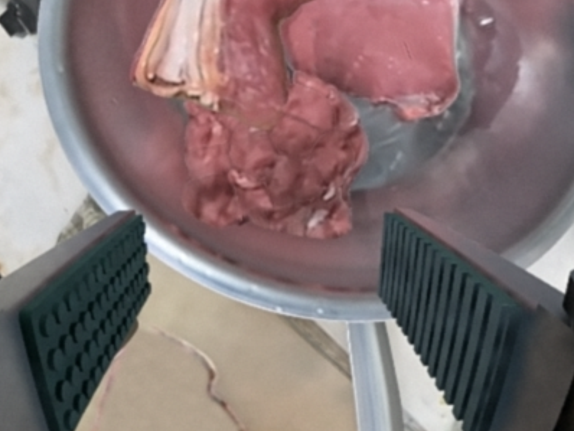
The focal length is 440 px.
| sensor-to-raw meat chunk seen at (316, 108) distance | 9.2 in. |
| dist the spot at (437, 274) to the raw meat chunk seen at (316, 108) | 6.9 in. |
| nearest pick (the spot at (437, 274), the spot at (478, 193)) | The spot at (437, 274). |
